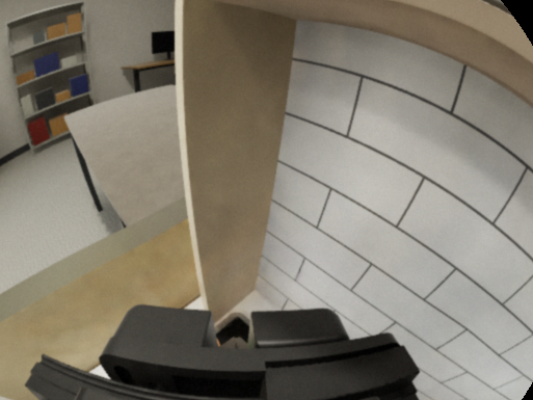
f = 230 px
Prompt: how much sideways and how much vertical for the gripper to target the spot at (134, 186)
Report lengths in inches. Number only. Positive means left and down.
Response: (8.6, -1.7)

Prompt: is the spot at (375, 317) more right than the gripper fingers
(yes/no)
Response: yes

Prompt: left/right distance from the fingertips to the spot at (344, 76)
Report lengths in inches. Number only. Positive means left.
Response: -2.4

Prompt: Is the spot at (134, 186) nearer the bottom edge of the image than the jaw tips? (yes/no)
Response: no

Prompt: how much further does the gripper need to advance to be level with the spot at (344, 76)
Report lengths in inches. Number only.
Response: 0.5

